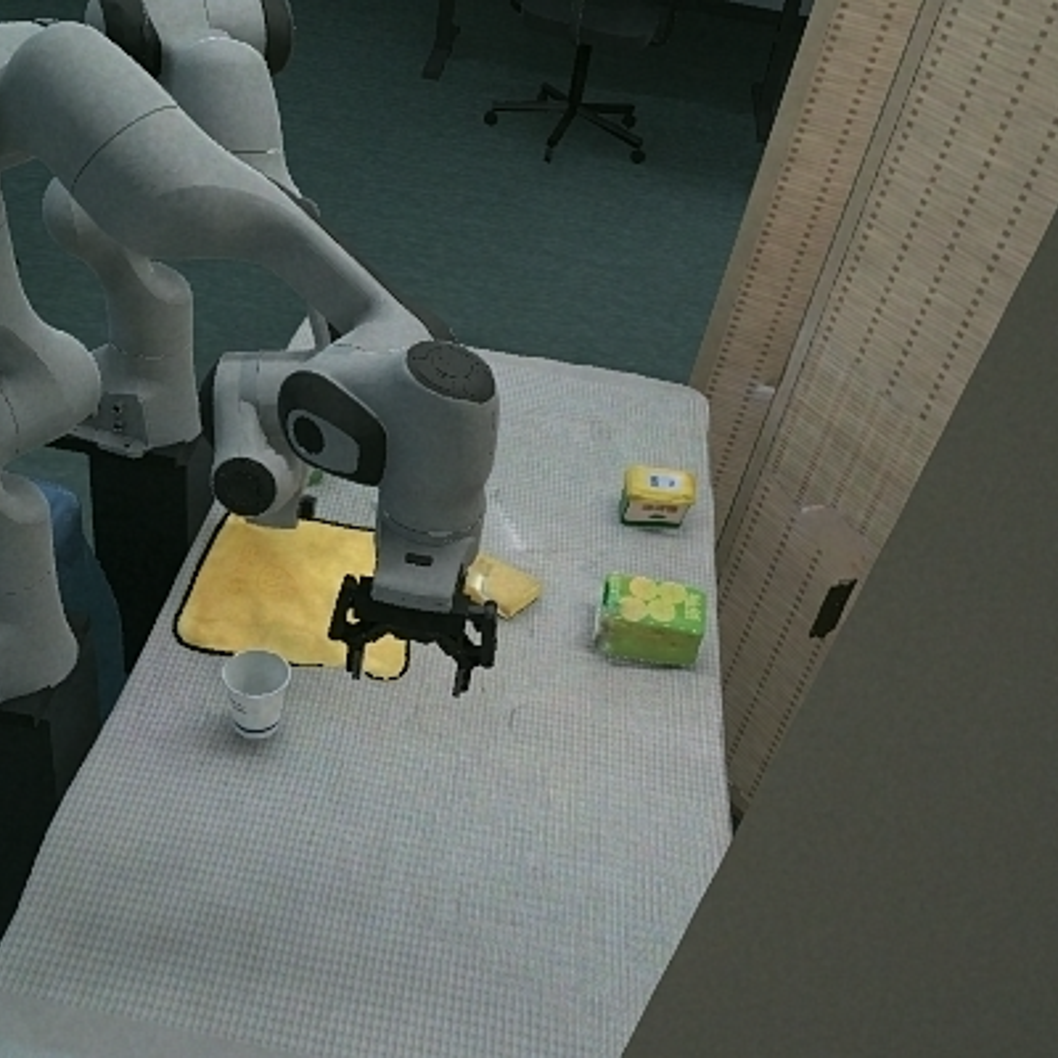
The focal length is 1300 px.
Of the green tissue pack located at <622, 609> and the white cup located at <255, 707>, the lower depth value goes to the white cup.
